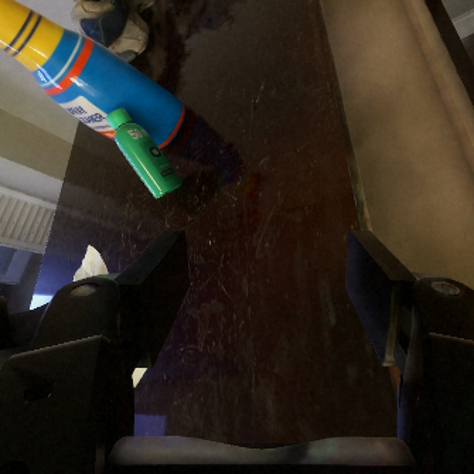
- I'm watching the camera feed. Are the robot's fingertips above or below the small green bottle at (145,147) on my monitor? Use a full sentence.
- In the picture, the robot's fingertips are below the small green bottle at (145,147).
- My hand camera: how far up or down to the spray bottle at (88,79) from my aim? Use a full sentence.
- On the wrist cam picture, the spray bottle at (88,79) is away from where the fingers aim, vertically, by 0.085 m up.
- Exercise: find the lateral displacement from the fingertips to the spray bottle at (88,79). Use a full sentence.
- The TCP must translate sideways to align with the spray bottle at (88,79), by 0.173 m to the left.
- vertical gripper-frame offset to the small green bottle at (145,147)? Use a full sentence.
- In the end effector frame, the vertical misalignment between the approach axis and the small green bottle at (145,147) is 0.020 m up.
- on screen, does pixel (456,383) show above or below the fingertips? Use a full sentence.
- Pixel (456,383) appears below the fingertips in the camera image.
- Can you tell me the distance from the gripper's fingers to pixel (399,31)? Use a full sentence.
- Measured at the fingertips, my distance to pixel (399,31) is 0.422 m.
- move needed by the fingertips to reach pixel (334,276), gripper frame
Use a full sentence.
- Getting the fingertips onto pixel (334,276) requires moving 0.047 m to the right, 0.059 m down and 0.099 m forward.
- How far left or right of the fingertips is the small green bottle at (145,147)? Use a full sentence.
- The horizontal offset in the image from the tool tip to the small green bottle at (145,147) is 0.124 m to the left.
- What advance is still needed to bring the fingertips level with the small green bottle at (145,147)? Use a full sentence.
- To be level with the small green bottle at (145,147), the gripper must still advance 0.223 m.
